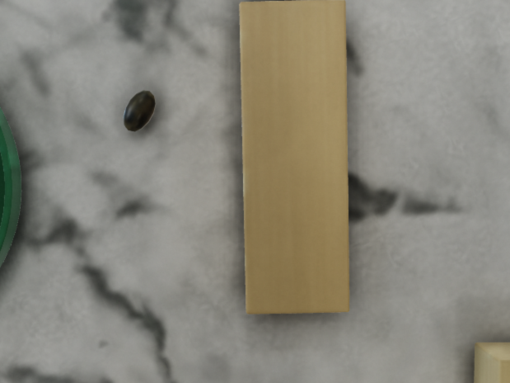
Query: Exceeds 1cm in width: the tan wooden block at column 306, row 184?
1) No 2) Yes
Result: 2
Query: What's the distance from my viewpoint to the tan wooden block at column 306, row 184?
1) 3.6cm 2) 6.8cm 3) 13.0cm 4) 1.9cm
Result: 3
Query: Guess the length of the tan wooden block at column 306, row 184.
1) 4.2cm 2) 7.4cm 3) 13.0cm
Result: 2
